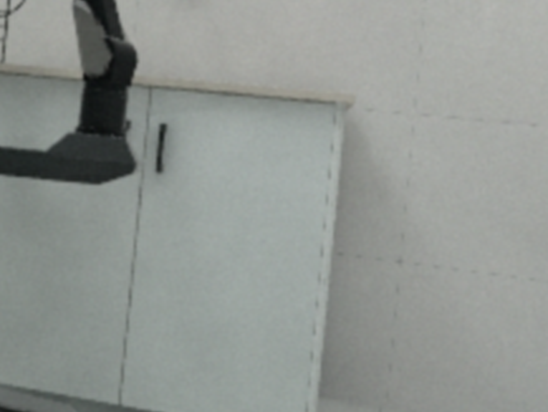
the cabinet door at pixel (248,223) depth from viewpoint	151 cm
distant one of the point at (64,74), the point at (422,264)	the point at (422,264)
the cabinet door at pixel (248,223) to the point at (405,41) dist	81 cm
